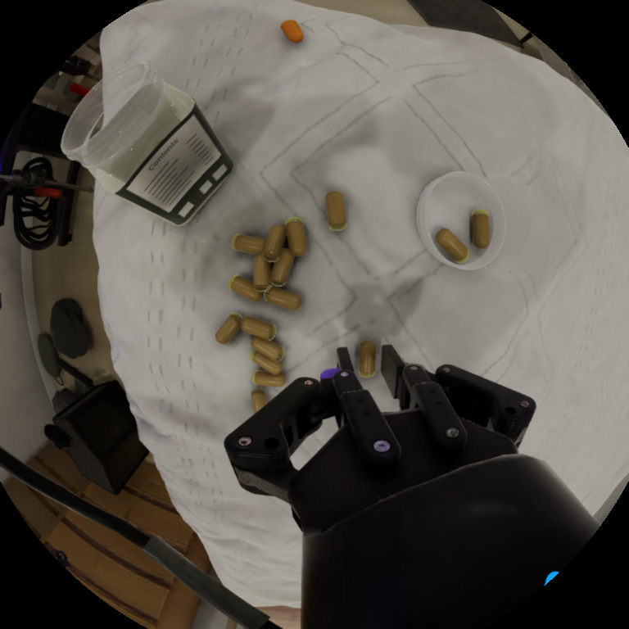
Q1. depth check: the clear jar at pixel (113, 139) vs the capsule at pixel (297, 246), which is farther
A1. The capsule

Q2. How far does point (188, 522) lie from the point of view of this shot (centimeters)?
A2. 29.2 centimeters

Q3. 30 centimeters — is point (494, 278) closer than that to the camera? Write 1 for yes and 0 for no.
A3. 1

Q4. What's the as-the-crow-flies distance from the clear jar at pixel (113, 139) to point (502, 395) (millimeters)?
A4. 212 millimeters

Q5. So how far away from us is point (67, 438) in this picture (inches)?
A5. 26.1 inches

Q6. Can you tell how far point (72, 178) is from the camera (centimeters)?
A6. 69.3 centimeters

